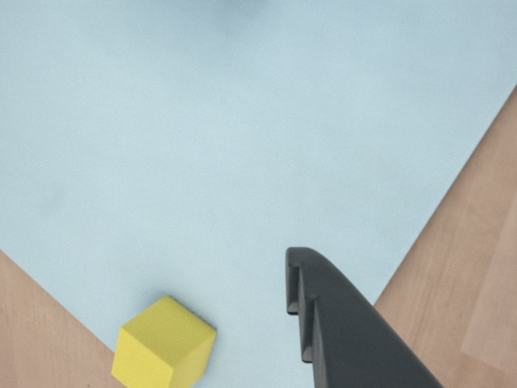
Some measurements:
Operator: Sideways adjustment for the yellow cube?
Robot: left by 2 centimeters
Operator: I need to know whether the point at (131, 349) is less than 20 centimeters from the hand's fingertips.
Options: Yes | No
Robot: Yes
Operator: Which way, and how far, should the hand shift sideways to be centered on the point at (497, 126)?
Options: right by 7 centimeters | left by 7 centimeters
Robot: right by 7 centimeters
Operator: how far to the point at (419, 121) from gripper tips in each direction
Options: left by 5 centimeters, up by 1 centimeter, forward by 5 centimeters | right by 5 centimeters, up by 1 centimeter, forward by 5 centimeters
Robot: right by 5 centimeters, up by 1 centimeter, forward by 5 centimeters
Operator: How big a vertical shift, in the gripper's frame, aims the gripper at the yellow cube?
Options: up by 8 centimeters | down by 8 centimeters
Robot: down by 8 centimeters
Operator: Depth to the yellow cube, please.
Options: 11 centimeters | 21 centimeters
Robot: 21 centimeters
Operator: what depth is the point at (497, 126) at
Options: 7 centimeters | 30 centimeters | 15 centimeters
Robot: 15 centimeters
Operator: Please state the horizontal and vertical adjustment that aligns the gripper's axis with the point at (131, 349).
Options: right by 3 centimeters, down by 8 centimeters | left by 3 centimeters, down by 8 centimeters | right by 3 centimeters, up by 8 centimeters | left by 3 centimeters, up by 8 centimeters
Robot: left by 3 centimeters, down by 8 centimeters
